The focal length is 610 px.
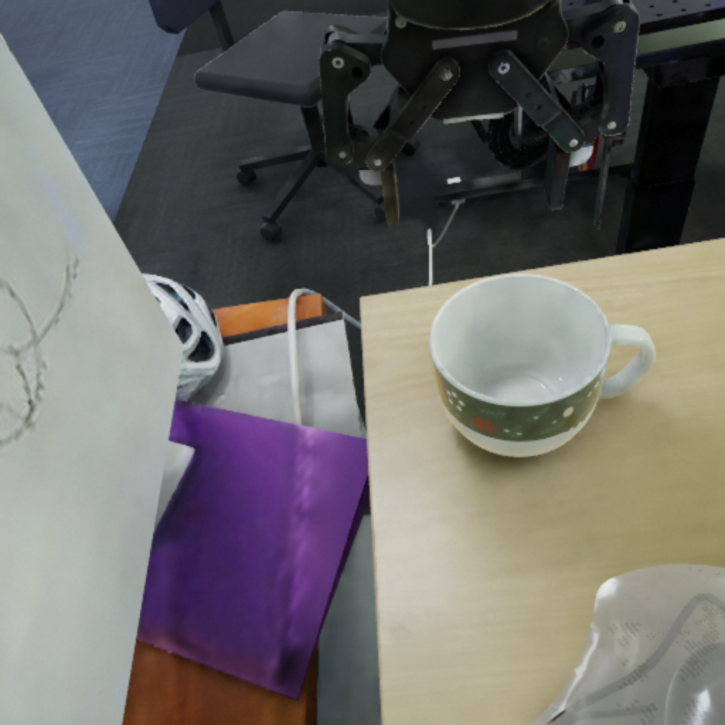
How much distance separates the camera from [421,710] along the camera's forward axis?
0.36 metres

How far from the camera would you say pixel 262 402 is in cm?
72.0

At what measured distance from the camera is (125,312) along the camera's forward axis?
1.719 feet

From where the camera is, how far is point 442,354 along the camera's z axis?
454mm

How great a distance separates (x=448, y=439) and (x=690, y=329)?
0.727 feet

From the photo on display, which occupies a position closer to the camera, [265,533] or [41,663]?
[41,663]

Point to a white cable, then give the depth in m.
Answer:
(289, 324), 0.725 m

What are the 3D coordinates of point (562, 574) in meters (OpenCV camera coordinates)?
(0.129, 0.137, 0.391)

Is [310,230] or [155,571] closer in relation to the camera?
[155,571]

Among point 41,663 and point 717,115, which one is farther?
point 717,115

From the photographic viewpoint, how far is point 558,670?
1.169ft

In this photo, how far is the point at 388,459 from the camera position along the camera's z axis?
0.47m

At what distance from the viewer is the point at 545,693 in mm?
350

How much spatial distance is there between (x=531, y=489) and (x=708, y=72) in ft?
1.91

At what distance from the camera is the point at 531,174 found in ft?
5.71

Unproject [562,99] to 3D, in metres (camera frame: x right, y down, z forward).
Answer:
(0.103, -0.135, 0.311)

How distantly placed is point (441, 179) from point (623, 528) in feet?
5.49

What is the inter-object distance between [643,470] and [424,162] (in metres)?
1.74
